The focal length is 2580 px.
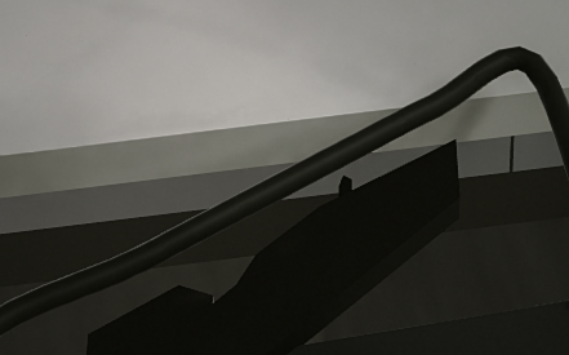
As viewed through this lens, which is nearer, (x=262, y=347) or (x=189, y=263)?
(x=262, y=347)

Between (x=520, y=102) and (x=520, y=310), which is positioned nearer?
(x=520, y=310)

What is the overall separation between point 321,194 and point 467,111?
34.74 inches

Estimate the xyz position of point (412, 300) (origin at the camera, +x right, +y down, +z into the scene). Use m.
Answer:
(0.095, 0.092, 1.924)

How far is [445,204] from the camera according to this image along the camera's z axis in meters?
0.966

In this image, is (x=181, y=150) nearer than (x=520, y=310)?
No

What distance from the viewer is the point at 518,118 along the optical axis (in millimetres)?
1044

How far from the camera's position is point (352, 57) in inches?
41.28

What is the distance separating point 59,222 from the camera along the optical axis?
1898 mm

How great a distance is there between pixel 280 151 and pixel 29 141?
10.1cm

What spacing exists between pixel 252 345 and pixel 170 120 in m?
0.137

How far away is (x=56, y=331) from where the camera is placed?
75.23 inches

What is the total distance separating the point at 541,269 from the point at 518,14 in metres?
0.895

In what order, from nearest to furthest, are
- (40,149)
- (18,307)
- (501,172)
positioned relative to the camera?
(18,307) → (40,149) → (501,172)

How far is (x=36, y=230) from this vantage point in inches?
74.84

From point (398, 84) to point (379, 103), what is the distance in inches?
0.52

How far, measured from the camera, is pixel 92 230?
191.0 cm

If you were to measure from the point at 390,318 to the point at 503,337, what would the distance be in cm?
97.9

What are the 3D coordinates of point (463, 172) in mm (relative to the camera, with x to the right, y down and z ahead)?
(134, -4, 1922)

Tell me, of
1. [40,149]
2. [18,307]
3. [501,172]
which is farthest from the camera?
[501,172]

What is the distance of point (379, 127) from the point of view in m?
0.974

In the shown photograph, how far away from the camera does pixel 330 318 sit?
3.091 ft

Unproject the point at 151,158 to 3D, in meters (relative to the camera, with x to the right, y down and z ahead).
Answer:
(-0.053, -0.008, 1.029)
